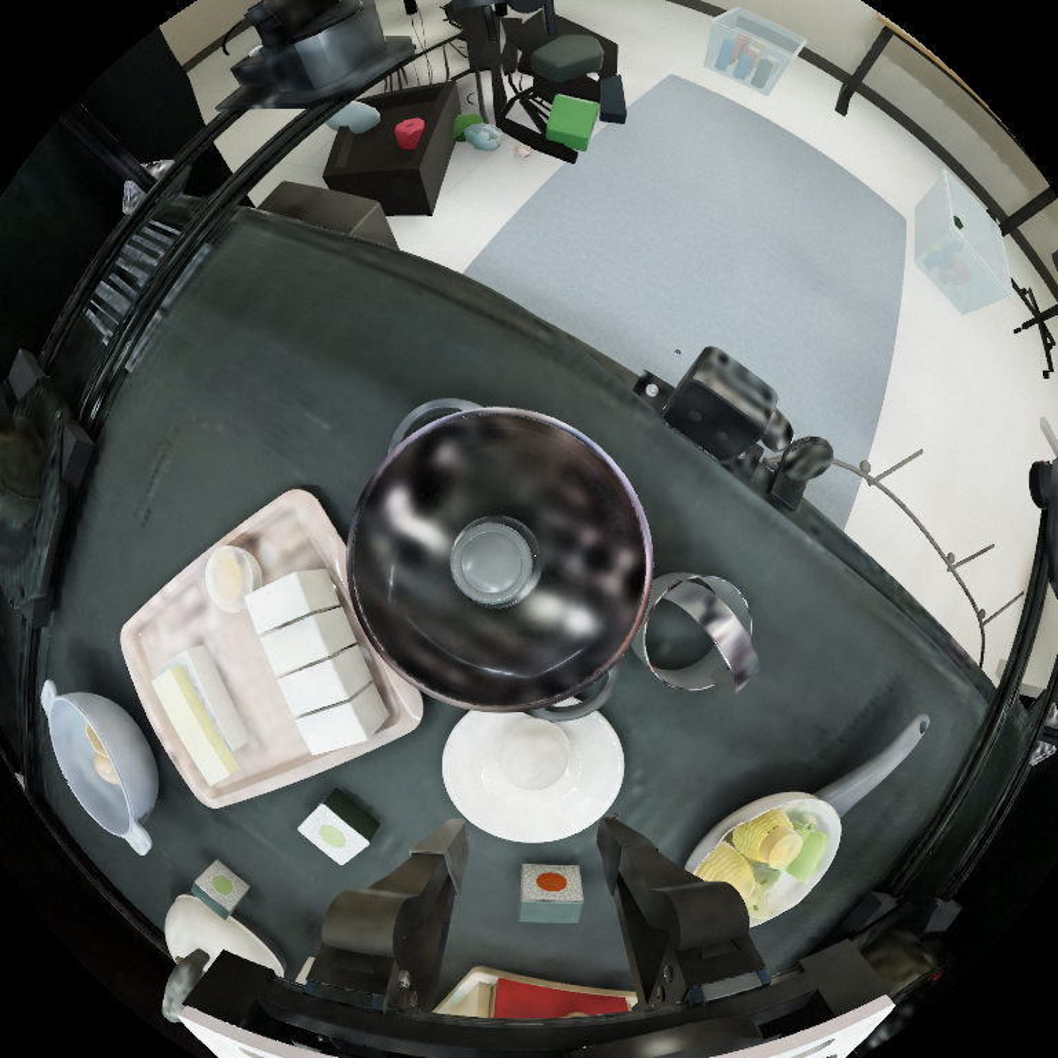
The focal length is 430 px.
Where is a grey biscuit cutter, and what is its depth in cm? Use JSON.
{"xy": [739, 652], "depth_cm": 14.8}
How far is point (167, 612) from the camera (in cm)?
22.2
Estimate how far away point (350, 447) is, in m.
0.227
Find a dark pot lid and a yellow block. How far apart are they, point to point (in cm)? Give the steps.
Dark pot lid: pixel (475, 579), depth ≈ 13.6 cm
Yellow block: pixel (211, 755), depth ≈ 18.3 cm
Offset in the image plane ≈ 21.0 cm
Depth offset = 18.3 - 13.6 = 4.7 cm
Straight-line distance = √(offset in the image plane² + depth offset²) = √(21.0² + 4.7²) = 21.5 cm
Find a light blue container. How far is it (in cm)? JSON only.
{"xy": [115, 723], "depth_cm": 18.5}
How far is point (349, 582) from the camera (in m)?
0.161
